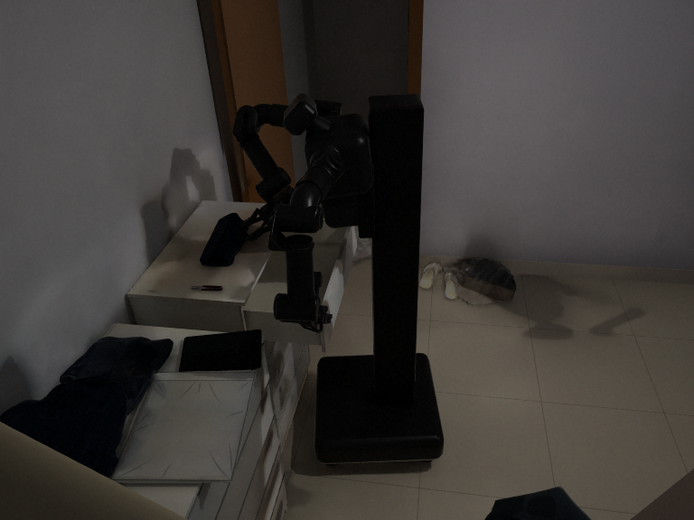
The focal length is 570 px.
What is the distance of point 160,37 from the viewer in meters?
2.204

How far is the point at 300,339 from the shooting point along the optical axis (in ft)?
6.731

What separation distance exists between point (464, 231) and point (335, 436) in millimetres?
1784

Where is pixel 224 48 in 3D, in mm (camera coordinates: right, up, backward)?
(-599, 1037, -2804)

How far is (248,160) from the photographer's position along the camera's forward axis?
316.4 cm

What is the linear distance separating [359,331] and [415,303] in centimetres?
115.5

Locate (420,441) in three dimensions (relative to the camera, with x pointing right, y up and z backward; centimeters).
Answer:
(31.6, -77.8, -246.1)

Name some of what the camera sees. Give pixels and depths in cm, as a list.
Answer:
- black rectangular slab (241, 351): 182.0 cm
- dark denim jeans (227, 239): 221.6 cm

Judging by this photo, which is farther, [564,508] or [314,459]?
[314,459]

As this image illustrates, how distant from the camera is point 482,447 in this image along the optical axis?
2680 millimetres

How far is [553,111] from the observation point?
3.238m

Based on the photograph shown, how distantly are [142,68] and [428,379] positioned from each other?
1.836 meters

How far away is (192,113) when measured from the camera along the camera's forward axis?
2.524 metres

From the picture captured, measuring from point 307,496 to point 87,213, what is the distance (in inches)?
59.46

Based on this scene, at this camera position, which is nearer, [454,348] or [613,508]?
[613,508]

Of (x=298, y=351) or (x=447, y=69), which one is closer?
(x=298, y=351)

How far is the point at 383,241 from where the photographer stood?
2.136 metres

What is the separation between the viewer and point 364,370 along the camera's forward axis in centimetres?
281.8
